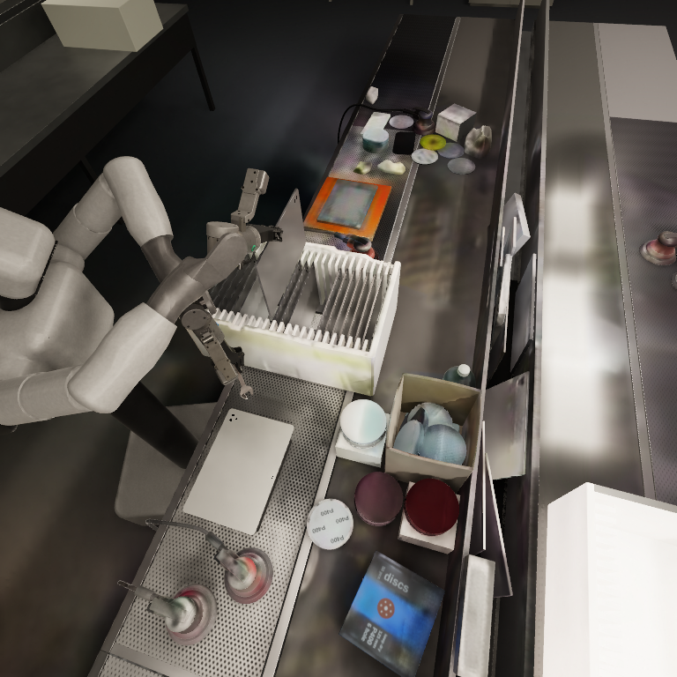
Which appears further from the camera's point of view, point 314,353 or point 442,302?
point 442,302

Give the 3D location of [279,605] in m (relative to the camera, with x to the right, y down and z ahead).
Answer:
(-0.142, 0.646, 1.003)

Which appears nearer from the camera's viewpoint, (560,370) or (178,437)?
(560,370)

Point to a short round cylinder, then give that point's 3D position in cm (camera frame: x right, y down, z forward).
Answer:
[378, 141], at (18.9, -92.7, 194.9)

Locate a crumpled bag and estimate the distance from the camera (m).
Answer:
[476,138], 1.940 m

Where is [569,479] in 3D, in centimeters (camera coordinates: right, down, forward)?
(62.6, 38.2, 112.5)

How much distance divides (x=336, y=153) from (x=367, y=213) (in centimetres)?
48.4

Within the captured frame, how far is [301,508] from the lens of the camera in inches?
44.19

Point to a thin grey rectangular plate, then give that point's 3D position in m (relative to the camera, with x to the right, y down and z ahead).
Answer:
(284, 256), at (-0.146, -0.221, 1.113)

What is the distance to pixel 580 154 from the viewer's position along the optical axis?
74.55 inches

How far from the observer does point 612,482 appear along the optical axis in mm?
1113

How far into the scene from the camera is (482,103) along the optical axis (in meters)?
2.175

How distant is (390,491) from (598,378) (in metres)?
0.749

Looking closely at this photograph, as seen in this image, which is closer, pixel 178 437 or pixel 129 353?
pixel 129 353

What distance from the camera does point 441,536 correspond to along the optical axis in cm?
98.5

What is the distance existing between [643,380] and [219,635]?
137.7cm

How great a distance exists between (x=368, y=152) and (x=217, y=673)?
200.8 centimetres

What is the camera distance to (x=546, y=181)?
1.806m

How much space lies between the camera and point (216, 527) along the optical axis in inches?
43.60

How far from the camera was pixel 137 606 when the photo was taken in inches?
40.11
